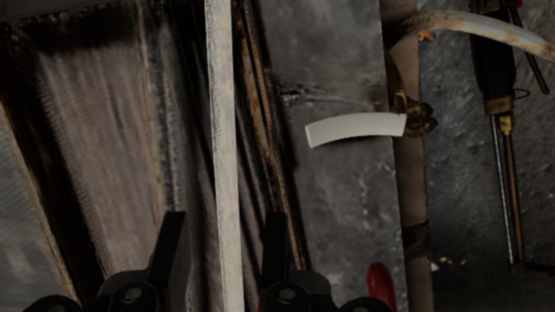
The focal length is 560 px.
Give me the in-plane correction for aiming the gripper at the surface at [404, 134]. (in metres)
right: 0.062 m, then up: 0.024 m
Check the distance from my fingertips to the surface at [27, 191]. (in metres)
0.087 m
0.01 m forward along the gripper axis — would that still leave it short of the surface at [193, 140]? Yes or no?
yes
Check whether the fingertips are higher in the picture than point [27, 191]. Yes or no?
no
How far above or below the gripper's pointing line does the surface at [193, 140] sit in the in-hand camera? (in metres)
up: 0.022 m
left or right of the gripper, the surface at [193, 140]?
left
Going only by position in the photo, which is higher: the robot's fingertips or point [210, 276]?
the robot's fingertips
